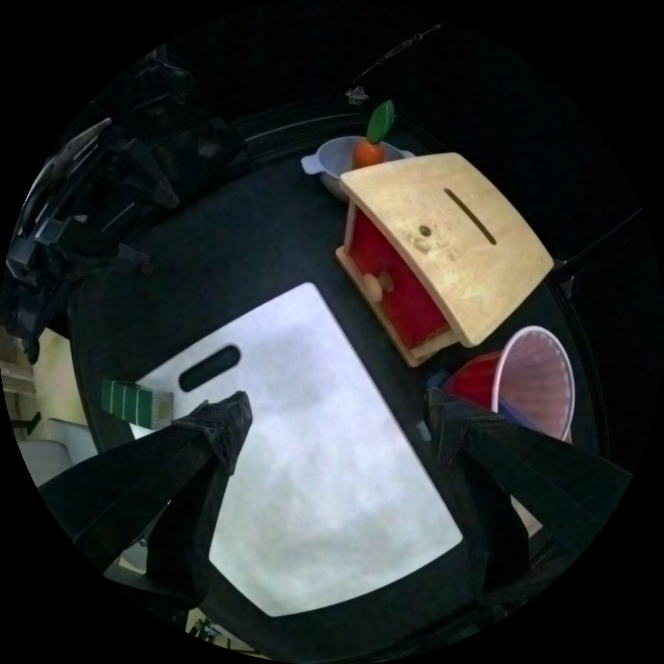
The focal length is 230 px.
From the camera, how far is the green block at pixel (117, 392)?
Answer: 15.9 centimeters
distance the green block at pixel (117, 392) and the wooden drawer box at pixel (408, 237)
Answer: 29.6 centimeters
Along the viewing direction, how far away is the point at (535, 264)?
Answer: 13.0 centimeters
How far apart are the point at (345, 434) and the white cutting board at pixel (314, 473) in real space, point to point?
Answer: 4.8 centimeters
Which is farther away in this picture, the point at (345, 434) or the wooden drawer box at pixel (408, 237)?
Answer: the point at (345, 434)
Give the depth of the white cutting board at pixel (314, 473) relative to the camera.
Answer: 18.6 centimeters
